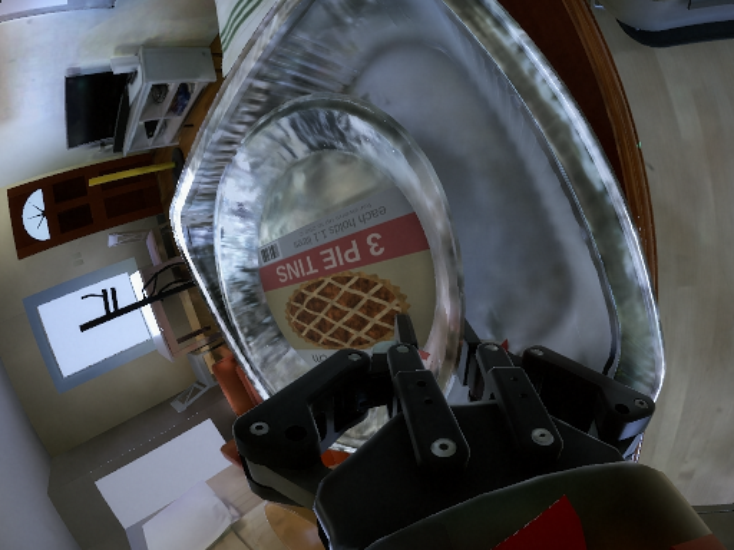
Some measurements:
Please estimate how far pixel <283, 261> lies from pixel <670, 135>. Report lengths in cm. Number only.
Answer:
35.3
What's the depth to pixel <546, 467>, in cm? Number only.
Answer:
6.1
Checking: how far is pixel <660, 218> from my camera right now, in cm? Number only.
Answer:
21.3
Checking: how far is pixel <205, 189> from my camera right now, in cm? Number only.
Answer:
24.8
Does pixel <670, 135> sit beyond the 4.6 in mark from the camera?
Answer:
yes
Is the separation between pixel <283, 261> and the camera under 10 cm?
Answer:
no
